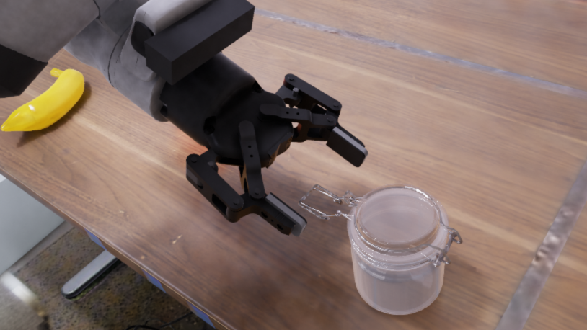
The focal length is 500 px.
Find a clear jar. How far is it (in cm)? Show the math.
Position in the image: (397, 273)
Edges: (352, 258), (437, 200)
Size in the image = √((437 - 352)² + (258 - 200)²) = 103 px
Physical size ≈ 8.5 cm
Depth = focal length × physical size / size in the image = 500 × 8.5 / 103 = 41.3 cm
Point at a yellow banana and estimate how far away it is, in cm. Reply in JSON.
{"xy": [65, 88], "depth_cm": 68.9}
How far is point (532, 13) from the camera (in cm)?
79.1
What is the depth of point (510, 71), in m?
0.681
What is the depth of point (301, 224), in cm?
39.1
